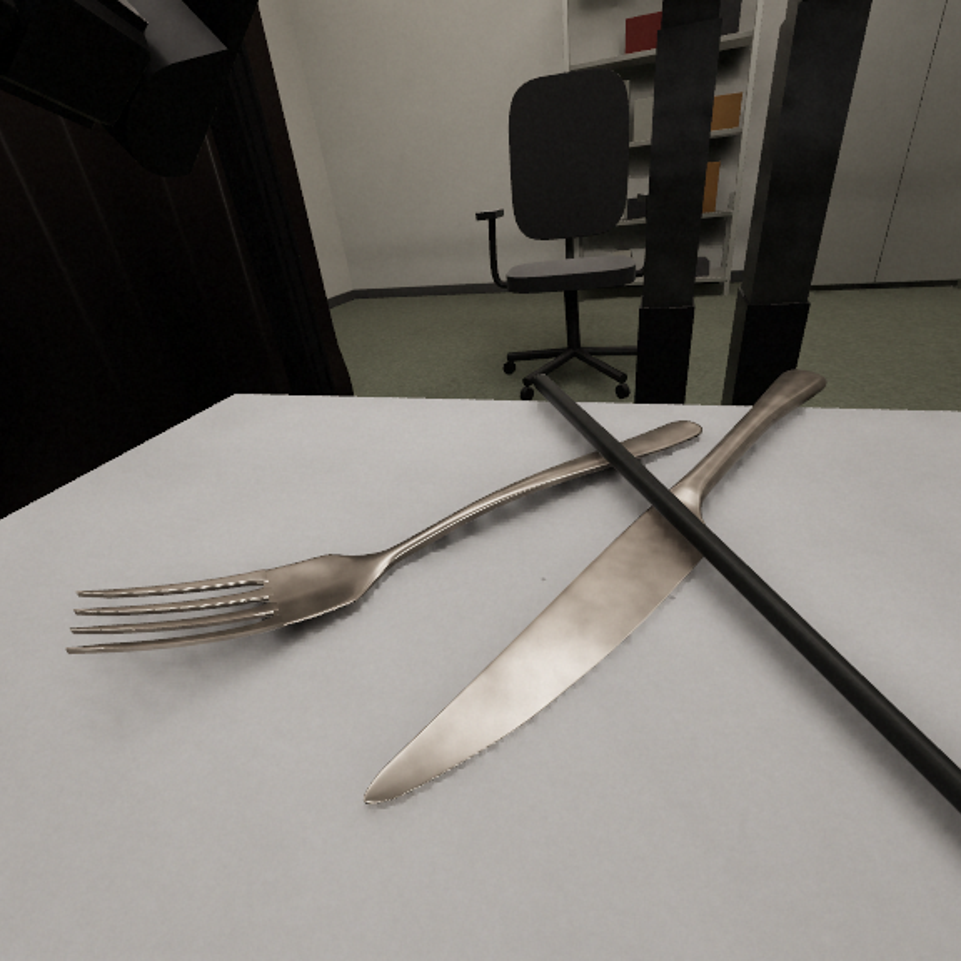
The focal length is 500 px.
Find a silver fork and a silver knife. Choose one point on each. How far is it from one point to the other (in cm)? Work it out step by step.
Silver fork: at (314, 579), depth ≈ 13.7 cm
Silver knife: at (456, 738), depth ≈ 9.5 cm
Gap across the image ≈ 4.7 cm
Depth gap = 13.7 − 9.5 = 4.2 cm
Distance = √(gap across the image² + depth gap²) = √(4.7² + 4.2²) = 6.3 cm
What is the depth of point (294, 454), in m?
0.215
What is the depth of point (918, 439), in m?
0.173
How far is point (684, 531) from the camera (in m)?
0.129
